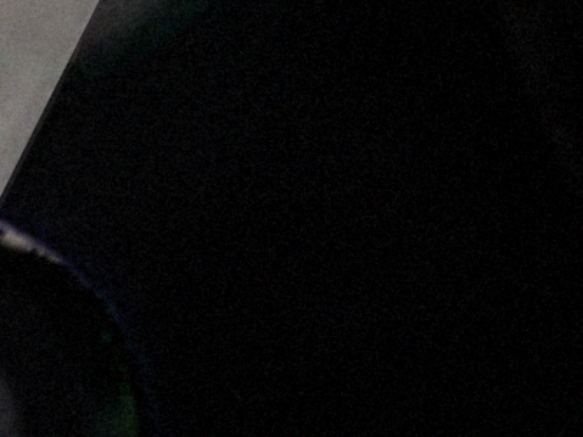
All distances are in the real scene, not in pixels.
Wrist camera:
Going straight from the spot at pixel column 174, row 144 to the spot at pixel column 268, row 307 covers 1.3 in.
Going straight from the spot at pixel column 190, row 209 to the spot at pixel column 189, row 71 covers 1.0 in.
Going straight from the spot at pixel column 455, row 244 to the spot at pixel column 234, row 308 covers 1.5 in.
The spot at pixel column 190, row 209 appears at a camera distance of 6.0 in.
